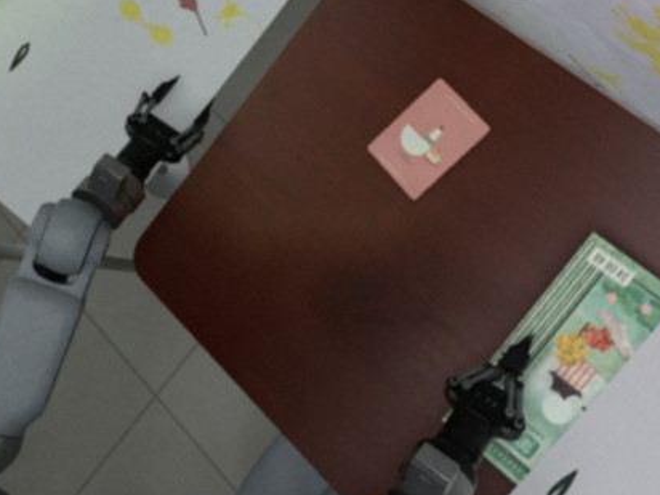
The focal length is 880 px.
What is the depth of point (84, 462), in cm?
214.6
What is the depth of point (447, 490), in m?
0.840
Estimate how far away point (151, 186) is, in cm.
219.2
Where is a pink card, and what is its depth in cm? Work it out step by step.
Position in the image: (452, 119)
Edge pixels: (390, 174), (465, 103)
Size in pixels = sqrt((465 - 390)**2 + (174 - 103)**2) = 103 px
Physical size ~ 13.3 cm
Depth = focal length * physical size / size in pixels = 880 * 13.3 / 103 = 113.6 cm
